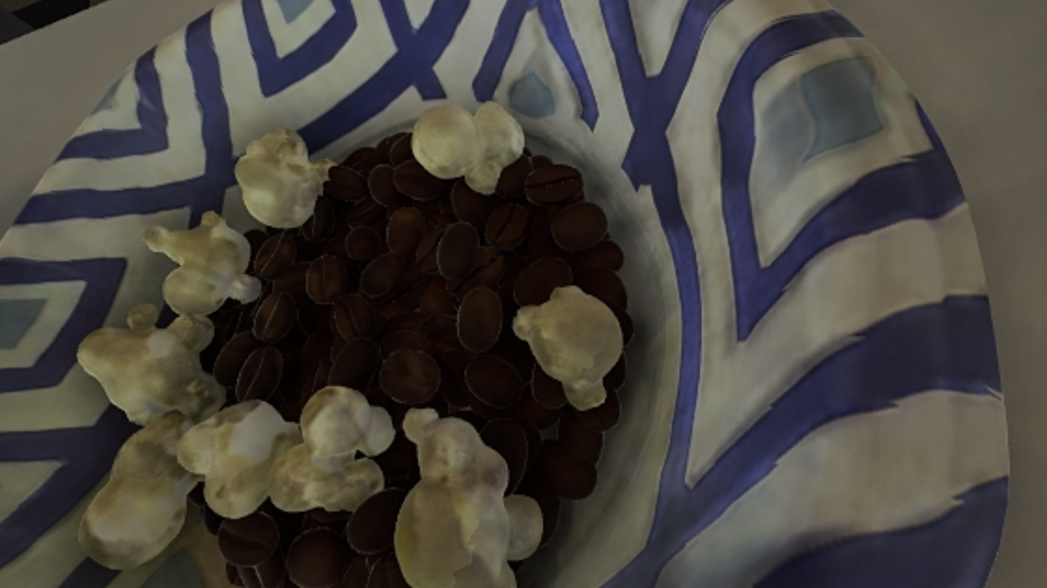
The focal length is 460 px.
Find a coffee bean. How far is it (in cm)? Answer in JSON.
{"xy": [454, 252], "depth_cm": 8.0}
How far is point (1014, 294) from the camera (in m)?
0.062
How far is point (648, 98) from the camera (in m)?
0.069
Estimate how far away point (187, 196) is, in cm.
10.6
